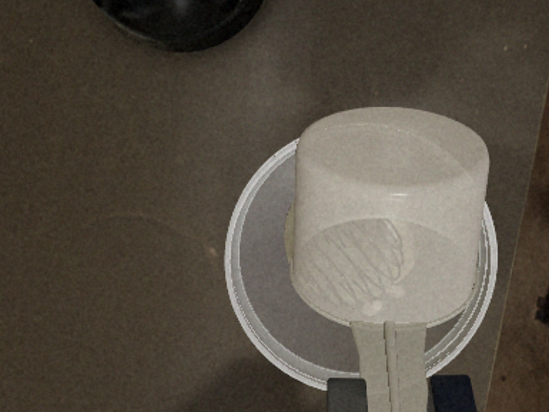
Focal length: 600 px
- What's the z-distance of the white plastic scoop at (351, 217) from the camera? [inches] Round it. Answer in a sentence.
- In this image, the depth of the white plastic scoop at (351, 217) is roughly 5 inches.
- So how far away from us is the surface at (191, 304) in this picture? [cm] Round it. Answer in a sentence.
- From the lens, the surface at (191, 304) is about 33 centimeters away.
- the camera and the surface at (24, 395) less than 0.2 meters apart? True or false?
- false
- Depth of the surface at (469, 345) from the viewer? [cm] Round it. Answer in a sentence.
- The range from the camera to the surface at (469, 345) is 31 centimeters.
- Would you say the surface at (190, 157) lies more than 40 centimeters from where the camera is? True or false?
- false
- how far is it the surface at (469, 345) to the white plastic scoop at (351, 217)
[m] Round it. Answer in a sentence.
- The surface at (469, 345) and the white plastic scoop at (351, 217) sit about 0.22 meters from each other.
